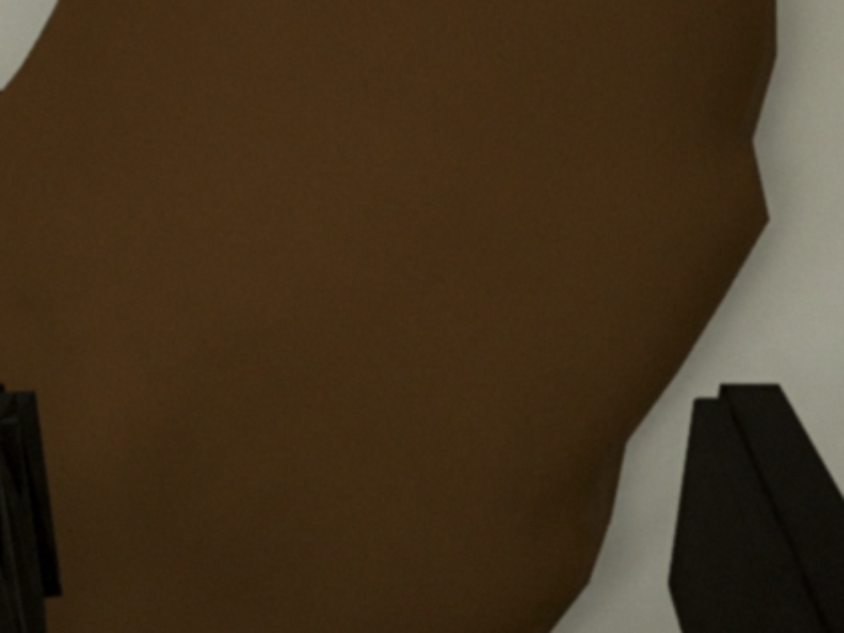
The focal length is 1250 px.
Compute the x-y correction (end-effector frame, no approach) needed to point the gripper at the spot at column 537, row 578. It needs 0.02 m right and 0.03 m down.
